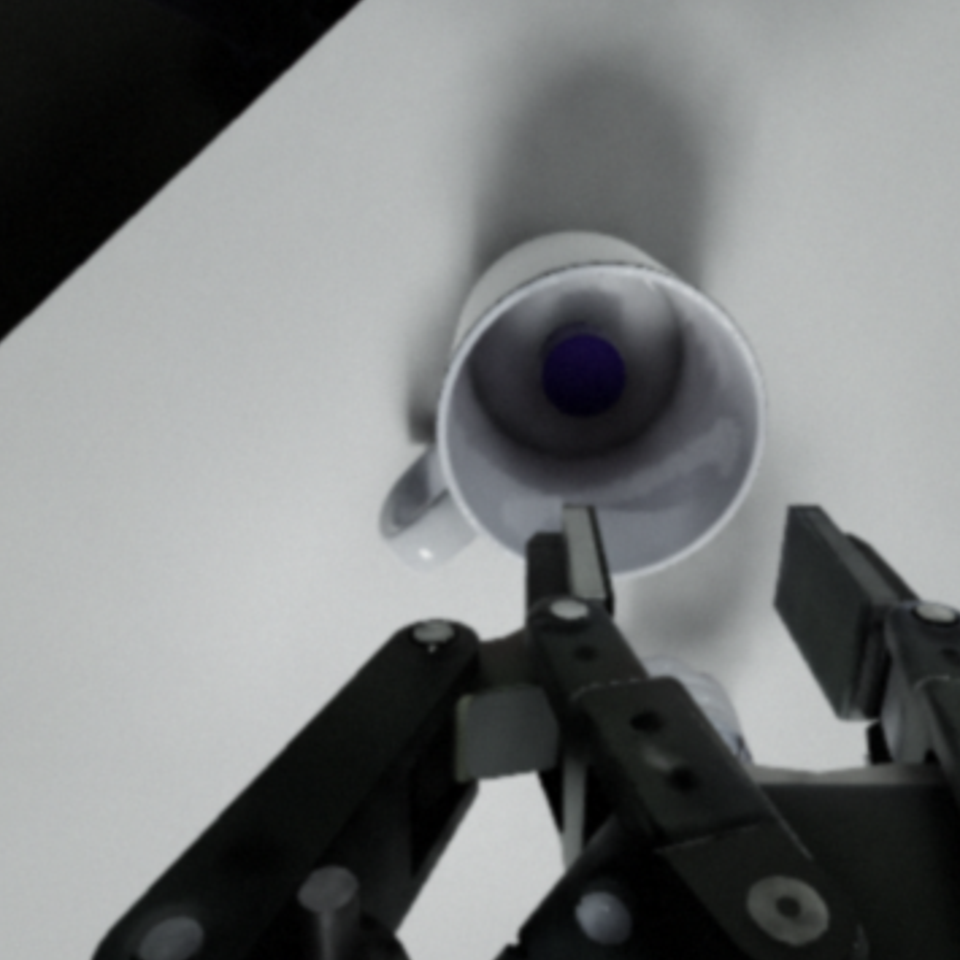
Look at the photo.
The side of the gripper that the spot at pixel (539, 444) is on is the left.
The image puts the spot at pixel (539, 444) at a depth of 32.6 centimeters.
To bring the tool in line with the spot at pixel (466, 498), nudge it left.
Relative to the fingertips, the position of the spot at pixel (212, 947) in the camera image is lower.
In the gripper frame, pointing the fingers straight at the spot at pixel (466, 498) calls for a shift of 4.7 centimeters left and 1.4 centimeters down.
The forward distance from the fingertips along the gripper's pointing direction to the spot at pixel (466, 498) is 6.5 centimeters.
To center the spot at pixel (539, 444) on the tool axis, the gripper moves 2.5 centimeters left and 3.1 centimeters down.
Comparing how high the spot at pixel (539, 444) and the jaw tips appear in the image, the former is higher.
